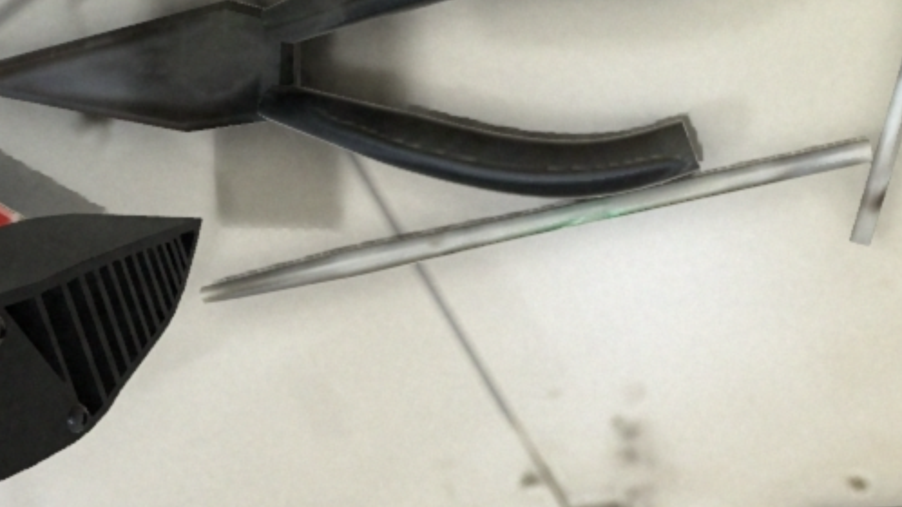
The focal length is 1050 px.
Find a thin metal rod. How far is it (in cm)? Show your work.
Location: (698, 189)
Endpoints: (201, 297), (871, 147)
Apparent size = √((871 - 201)² + (297 - 147)²) = 687 px
Actual size ≈ 14.8 cm
Depth = focal length × actual size / apparent size = 1050 × 14.8 / 687 = 22.6 cm
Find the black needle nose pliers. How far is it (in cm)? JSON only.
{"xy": [261, 62], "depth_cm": 22.1}
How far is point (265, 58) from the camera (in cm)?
22.0
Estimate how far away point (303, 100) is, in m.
0.219
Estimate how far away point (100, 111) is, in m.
0.229
